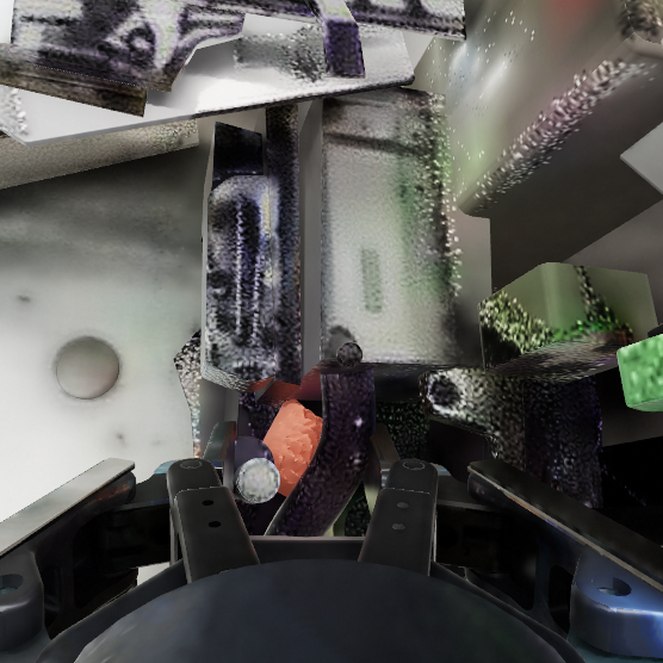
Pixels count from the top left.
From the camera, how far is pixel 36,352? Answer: approx. 25.5 cm
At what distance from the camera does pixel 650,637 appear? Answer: approx. 10.2 cm
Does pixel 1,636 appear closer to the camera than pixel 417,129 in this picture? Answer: yes
